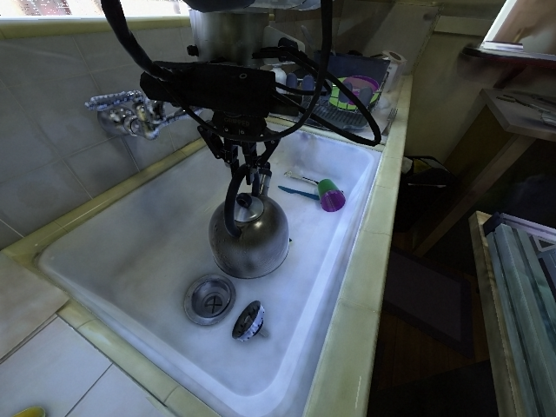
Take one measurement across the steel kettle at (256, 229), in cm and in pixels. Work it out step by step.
Actual span ~ 18.4 cm
Opposite edges: (216, 208), (289, 247)
Span in the image = sqrt((289 - 216)**2 + (247 - 208)**2) = 83 px
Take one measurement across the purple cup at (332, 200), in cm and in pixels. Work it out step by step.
Actual span ~ 7.8 cm
Opposite edges: (321, 206), (343, 195)
Span in the image = sqrt((343 - 321)**2 + (206 - 195)**2) = 25 px
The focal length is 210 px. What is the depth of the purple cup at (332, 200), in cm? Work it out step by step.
Distance = focal length * actual span / span in the image = 210 * 7.8 / 25 = 65.5 cm
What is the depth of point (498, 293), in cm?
32.5
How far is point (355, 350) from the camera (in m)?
0.26
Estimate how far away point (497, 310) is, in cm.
30.6
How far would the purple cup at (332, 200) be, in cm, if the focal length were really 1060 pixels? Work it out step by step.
Distance = focal length * actual span / span in the image = 1060 * 7.8 / 25 = 330.7 cm
